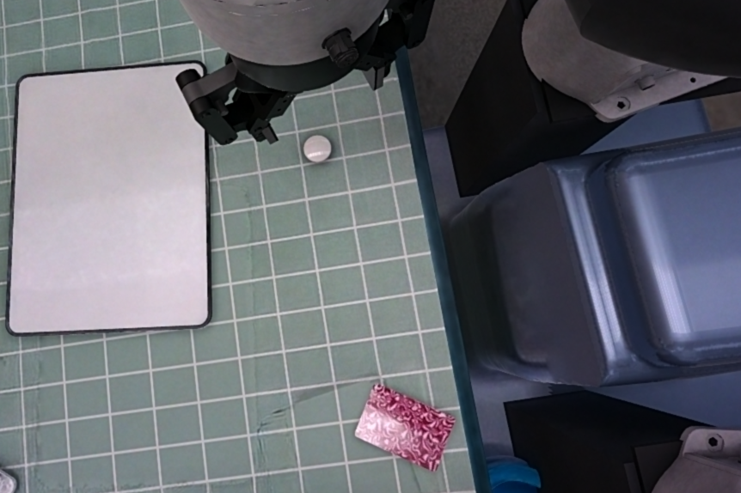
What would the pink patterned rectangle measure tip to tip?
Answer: Lengthwise, the pink patterned rectangle comes in at around 85 millimetres.
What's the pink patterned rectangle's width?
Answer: In reality, the pink patterned rectangle is 55 millimetres wide.
